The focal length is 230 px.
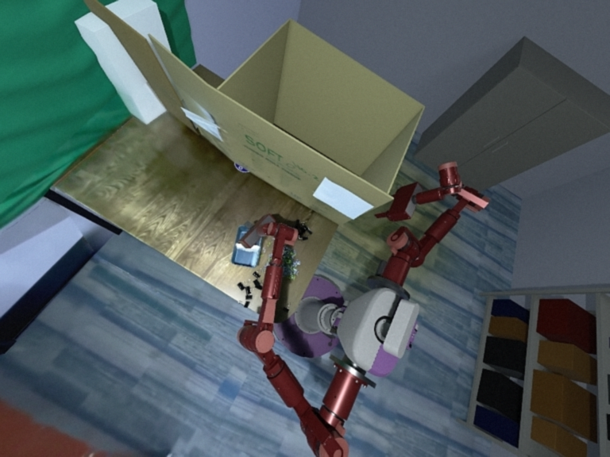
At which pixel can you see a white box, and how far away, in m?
(134, 93), 1.154 m

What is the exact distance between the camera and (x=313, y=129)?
143.9 centimetres

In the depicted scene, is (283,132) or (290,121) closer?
(283,132)

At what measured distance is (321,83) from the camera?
1.159 metres

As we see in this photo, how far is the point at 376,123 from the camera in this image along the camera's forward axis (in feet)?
3.942

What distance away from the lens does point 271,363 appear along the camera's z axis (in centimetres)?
74.2

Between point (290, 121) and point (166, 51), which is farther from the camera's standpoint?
point (290, 121)

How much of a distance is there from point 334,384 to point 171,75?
1.335 m

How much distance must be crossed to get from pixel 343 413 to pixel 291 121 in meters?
1.494

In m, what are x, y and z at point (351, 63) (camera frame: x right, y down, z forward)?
(0.206, -0.735, 1.013)

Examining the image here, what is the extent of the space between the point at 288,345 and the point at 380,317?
99.3cm

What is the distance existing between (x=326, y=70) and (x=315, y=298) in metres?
1.412

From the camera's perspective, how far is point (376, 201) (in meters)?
0.912

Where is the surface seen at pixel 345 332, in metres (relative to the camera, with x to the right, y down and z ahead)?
(0.149, 0.379, 0.833)

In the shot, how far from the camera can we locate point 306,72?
1146 millimetres

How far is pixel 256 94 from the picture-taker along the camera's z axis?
3.529 feet

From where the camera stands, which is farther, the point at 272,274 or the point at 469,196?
the point at 469,196

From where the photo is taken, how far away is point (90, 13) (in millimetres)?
892

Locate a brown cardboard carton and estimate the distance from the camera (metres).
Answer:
[260, 90], 1.092 metres
